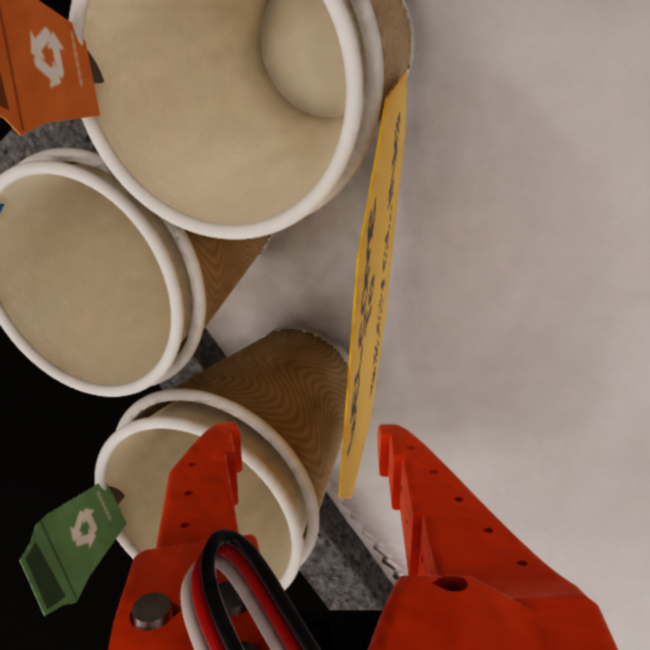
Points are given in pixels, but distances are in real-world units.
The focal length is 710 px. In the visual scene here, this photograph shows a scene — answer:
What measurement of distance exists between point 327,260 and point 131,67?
12.2cm

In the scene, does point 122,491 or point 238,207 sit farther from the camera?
point 122,491

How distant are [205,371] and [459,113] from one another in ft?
0.439

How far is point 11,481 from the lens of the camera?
1713mm

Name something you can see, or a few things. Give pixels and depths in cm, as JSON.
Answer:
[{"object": "yellow welcome sign", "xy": [375, 247], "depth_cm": 19.4}]

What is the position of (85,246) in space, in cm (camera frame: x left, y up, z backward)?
(9.3, 3.1, -27.5)

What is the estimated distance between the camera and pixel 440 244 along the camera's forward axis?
0.278 meters

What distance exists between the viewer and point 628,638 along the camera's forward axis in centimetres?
32.4

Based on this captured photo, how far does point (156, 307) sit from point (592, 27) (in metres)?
0.185

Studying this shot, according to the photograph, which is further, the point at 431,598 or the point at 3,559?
the point at 3,559

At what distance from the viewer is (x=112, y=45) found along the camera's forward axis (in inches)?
7.57

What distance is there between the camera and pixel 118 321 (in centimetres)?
27.2

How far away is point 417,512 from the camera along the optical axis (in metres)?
0.129

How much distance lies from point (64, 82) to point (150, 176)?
3.5 cm

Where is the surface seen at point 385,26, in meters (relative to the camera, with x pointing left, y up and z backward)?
(-0.016, 0.081, -0.192)

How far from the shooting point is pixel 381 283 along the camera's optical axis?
0.769ft

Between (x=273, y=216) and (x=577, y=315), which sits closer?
(x=273, y=216)

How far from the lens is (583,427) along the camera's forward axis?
28.8cm
